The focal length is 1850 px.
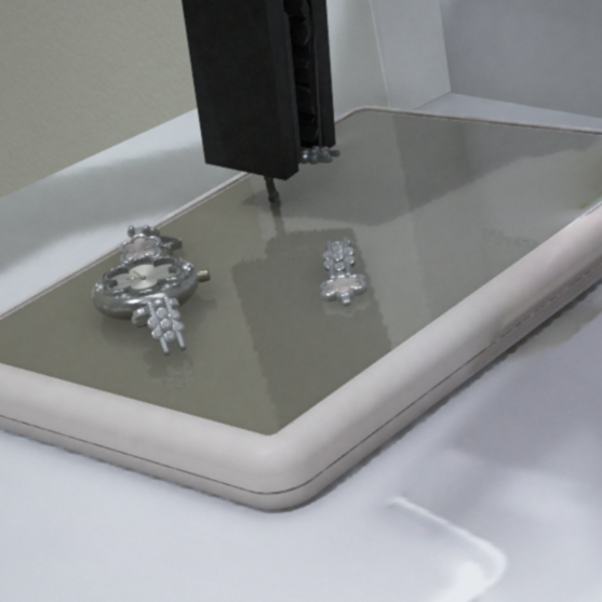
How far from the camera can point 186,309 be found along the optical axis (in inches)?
19.06

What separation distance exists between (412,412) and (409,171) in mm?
125

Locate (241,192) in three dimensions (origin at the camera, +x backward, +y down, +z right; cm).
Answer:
(-55.4, -3.2, -1.8)

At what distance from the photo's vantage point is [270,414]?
42.2cm

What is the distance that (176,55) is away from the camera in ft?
2.71

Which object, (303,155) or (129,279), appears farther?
(303,155)

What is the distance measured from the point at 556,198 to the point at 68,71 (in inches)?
17.72

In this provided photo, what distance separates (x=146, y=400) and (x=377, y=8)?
224 millimetres

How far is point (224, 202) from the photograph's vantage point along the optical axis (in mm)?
549

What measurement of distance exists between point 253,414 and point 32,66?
54.1cm

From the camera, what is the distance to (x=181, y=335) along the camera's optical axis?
0.46 metres

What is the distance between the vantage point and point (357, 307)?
1.525ft

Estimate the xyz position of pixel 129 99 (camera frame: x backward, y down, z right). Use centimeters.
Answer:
(-87.3, -9.5, -8.1)

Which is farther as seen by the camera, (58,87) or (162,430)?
(58,87)

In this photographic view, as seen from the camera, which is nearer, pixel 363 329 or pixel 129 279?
pixel 363 329

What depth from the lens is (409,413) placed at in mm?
435

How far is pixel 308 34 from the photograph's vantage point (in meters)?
0.51
